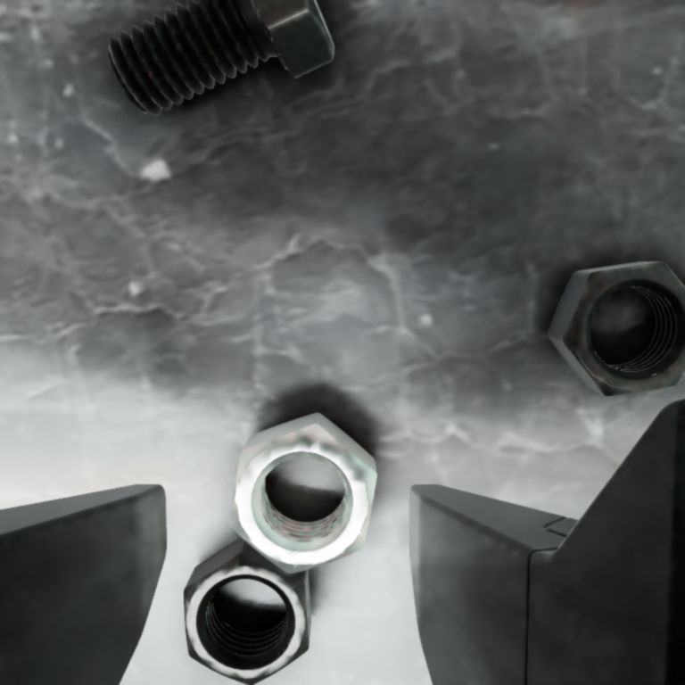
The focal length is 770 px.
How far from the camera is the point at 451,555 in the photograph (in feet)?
0.267

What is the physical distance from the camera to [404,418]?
0.139 metres

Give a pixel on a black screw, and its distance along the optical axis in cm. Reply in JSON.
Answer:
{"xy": [213, 53], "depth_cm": 11.9}

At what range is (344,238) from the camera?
0.136 meters

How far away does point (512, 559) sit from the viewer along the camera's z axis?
0.063 meters

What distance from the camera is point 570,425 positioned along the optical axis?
140 mm

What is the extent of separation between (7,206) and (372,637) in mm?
102

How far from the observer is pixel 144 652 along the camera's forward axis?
144mm

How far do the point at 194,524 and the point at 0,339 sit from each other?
0.048 meters

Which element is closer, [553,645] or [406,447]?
[553,645]

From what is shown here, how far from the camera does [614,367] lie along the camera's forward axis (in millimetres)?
132

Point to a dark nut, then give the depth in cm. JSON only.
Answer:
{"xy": [664, 353], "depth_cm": 12.9}

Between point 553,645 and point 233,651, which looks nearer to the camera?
point 553,645

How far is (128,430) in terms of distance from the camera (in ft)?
0.459

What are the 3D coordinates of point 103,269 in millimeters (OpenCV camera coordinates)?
(-42, -13, 137)

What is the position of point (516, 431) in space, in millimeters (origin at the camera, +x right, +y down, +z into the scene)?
(32, 16, 140)

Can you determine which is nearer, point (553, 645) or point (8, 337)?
point (553, 645)

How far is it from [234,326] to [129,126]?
39mm

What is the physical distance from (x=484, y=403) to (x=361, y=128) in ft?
0.175
